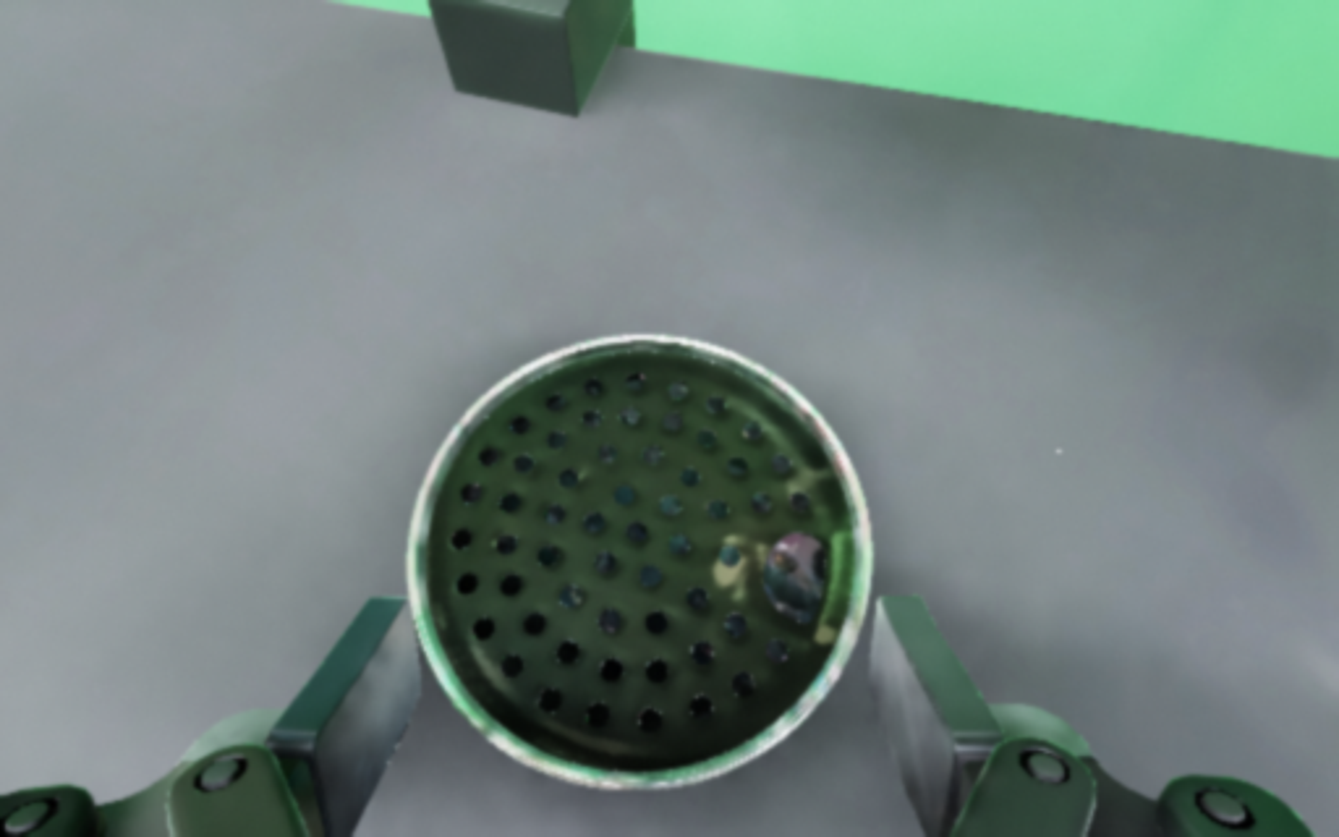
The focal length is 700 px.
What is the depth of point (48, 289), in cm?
20.4
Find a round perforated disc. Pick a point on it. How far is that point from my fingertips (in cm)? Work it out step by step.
Where the fingertips would meet: at (646, 604), depth ≈ 14.3 cm
Round perforated disc: at (670, 529), depth ≈ 13.9 cm
Forward = object depth - fingertip depth = 13.9 - 14.3 = -0.4 cm
Right of the fingertips ≈ 0.5 cm
Down from the fingertips ≈ -1.6 cm
Distance = √(forward² + right² + down²) = √((-0.4)² + 0.5² + (-1.6)²) = 1.7 cm
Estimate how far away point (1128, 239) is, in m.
0.215
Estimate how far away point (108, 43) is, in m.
0.252
